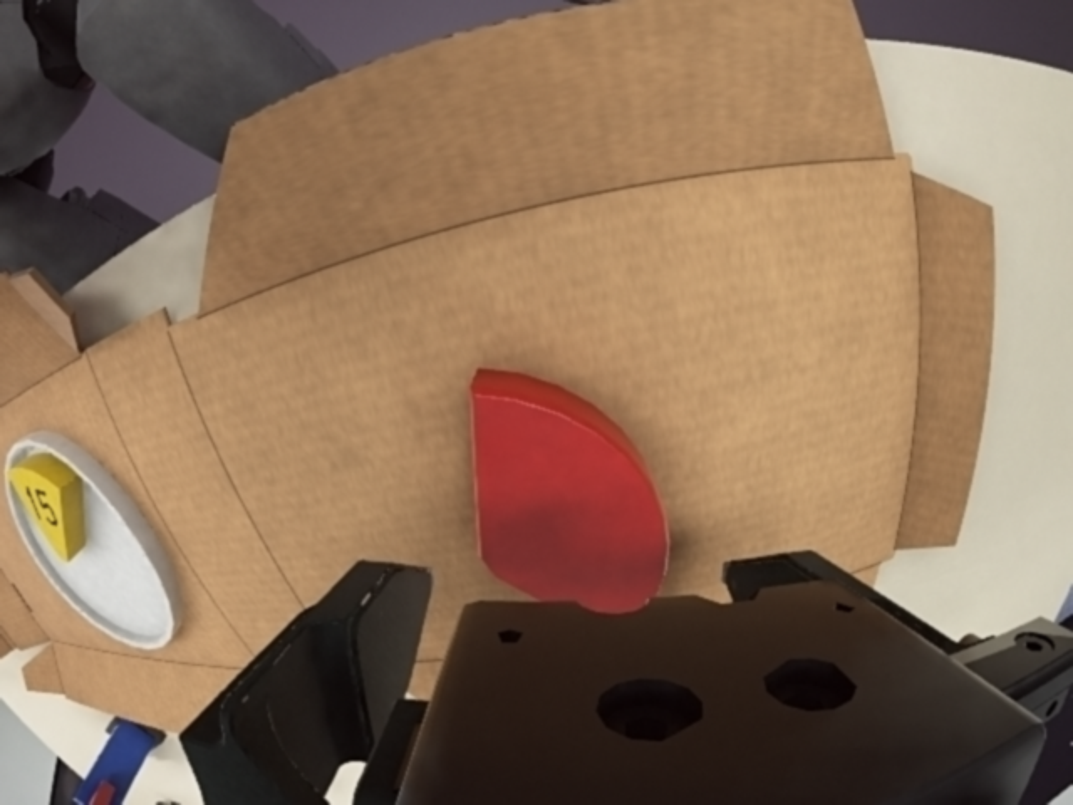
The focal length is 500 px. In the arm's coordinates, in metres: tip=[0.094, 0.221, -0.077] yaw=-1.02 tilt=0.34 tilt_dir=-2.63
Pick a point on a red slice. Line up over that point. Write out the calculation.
Red slice: pixel (540, 515)
Going straight down, the gripper lands at: (579, 550)
Offset right in the image: about -0.011 m
Offset up in the image: about 0.011 m
Image right, in the arm's axes = (cos(yaw), sin(yaw)) = (cos(-1.02), sin(-1.02)) = (0.523, -0.852)
Image up, in the arm's axes = (-sin(yaw), cos(yaw)) = (0.852, 0.523)
Move = offset right * image right + offset up * image up = -0.011 * (0.523, -0.852) + 0.011 * (0.852, 0.523) = (0.004, 0.015) m
Target = tip + move = (0.094, 0.221) + (0.004, 0.015) = (0.098, 0.236) m
Length of the move = sqrt(0.004^2 + 0.015^2) = 0.016 m
Lined up before moving (within 0.02 m)? 0.016 < 0.02, so yes
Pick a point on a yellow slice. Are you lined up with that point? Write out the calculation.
Yellow slice: pixel (56, 483)
Going straight down, the gripper lands at: (579, 550)
Offset right in the image: about -0.195 m
Offset up in the image: about 0.008 m
Image right, in the arm's axes = (cos(yaw), sin(yaw)) = (cos(-1.02), sin(-1.02)) = (0.523, -0.852)
Image up, in the arm's axes = (-sin(yaw), cos(yaw)) = (0.852, 0.523)
Move = offset right * image right + offset up * image up = -0.195 * (0.523, -0.852) + 0.008 * (0.852, 0.523) = (-0.095, 0.170) m
Target = tip + move = (0.094, 0.221) + (-0.095, 0.170) = (-0.001, 0.391) m
Length of the move = sqrt((-0.095)^2 + 0.170^2) = 0.195 m
Lined up (within 0.02 m)? 0.195 >= 0.02, so no
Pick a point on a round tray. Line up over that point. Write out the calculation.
Round tray: pixel (131, 560)
Going straight down, the gripper lands at: (579, 550)
Offset right in the image: about -0.184 m
Offset up in the image: about -0.038 m
Image right, in the arm's axes = (cos(yaw), sin(yaw)) = (cos(-1.02), sin(-1.02)) = (0.523, -0.852)
Image up, in the arm's axes = (-sin(yaw), cos(yaw)) = (0.852, 0.523)
Move = offset right * image right + offset up * image up = -0.184 * (0.523, -0.852) + (-0.038) * (0.852, 0.523) = (-0.129, 0.137) m
Target = tip + move = (0.094, 0.221) + (-0.129, 0.137) = (-0.035, 0.358) m
Length of the move = sqrt((-0.129)^2 + 0.137^2) = 0.188 m
Lined up before moving (within 0.02 m)? 0.188 >= 0.02, so no
